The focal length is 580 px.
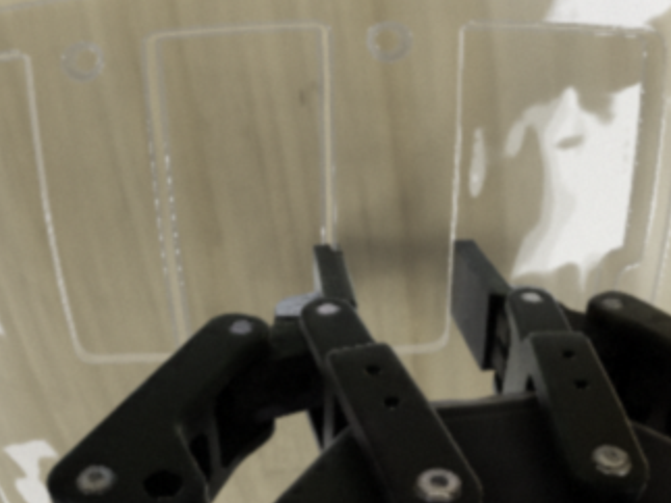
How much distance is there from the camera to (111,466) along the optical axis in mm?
76

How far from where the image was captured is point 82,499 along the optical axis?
0.07 metres

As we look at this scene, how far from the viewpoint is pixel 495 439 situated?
3.39 inches

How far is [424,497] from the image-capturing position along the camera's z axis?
0.222 ft

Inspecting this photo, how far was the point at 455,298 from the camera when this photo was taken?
16.2 cm
